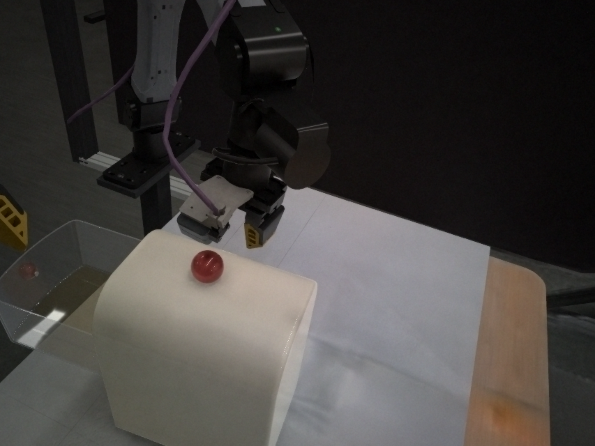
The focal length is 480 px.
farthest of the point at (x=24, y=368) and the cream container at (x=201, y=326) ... The point at (x=24, y=368).
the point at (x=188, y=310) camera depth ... 37 cm.
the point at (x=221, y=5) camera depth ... 46 cm.
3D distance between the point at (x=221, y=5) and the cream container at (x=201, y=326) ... 30 cm.
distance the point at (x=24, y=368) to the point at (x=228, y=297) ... 32 cm.
